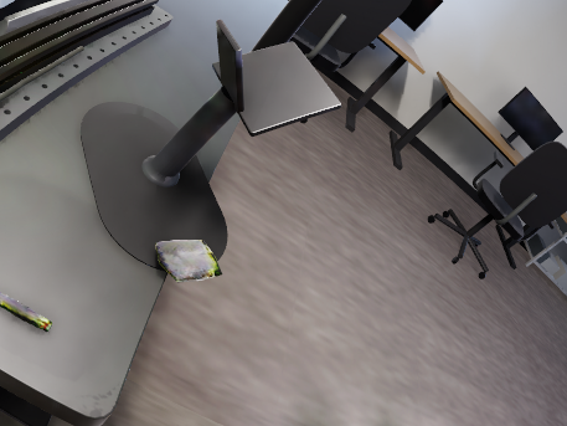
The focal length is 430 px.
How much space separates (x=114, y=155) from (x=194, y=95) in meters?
0.17

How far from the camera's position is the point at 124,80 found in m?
0.41

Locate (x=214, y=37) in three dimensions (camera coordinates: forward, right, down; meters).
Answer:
(0.612, -0.107, -0.263)

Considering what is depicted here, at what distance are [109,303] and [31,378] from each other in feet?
0.23

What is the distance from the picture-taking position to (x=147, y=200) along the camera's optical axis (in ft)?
1.04

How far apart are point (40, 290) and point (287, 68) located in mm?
237

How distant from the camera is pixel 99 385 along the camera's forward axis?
208 mm

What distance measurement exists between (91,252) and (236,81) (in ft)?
0.48

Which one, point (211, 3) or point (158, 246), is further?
point (211, 3)

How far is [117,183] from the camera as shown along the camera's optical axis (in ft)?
1.01

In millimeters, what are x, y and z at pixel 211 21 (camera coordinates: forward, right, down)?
(652, -120, -310)

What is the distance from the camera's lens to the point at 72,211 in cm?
27.2

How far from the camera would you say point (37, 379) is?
0.619 feet

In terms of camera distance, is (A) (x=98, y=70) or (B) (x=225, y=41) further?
(A) (x=98, y=70)

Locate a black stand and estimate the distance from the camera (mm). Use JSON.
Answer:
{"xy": [133, 175], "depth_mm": 324}

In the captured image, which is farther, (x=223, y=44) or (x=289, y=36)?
(x=289, y=36)

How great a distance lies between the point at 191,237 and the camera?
321 mm

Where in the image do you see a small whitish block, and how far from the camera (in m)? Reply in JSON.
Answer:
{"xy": [189, 267], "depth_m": 0.290}

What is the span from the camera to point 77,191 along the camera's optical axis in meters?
0.28
